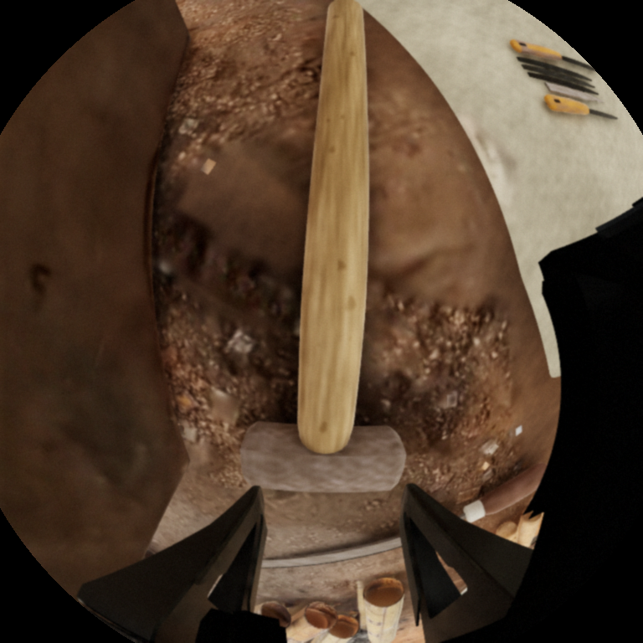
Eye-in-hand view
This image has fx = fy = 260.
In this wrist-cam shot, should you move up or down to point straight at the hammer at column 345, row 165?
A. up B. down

A

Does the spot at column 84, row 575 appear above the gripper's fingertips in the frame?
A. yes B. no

B

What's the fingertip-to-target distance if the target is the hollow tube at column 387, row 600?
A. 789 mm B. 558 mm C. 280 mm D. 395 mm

D

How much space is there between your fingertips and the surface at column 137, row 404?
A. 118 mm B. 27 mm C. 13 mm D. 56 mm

A

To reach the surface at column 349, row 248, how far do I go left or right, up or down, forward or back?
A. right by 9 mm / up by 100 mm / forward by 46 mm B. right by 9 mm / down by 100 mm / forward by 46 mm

A

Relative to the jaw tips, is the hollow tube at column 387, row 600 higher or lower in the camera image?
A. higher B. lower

B

